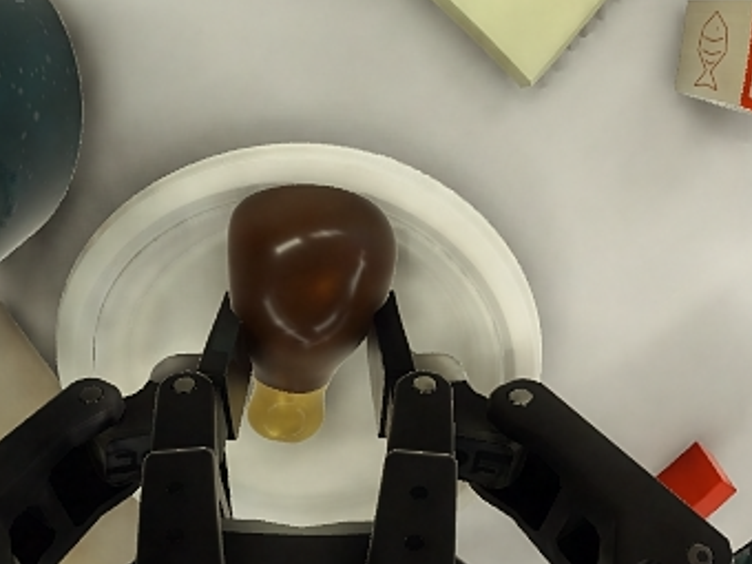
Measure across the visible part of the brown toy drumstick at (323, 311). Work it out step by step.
Physical size: about 3.5 cm
Edge pixels: (238, 316), (379, 308)
Size in pixels = sqrt((379 - 238)^2 + (316 - 308)^2) = 141 px
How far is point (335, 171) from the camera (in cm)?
12.0
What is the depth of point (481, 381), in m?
0.144
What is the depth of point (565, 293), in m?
0.149
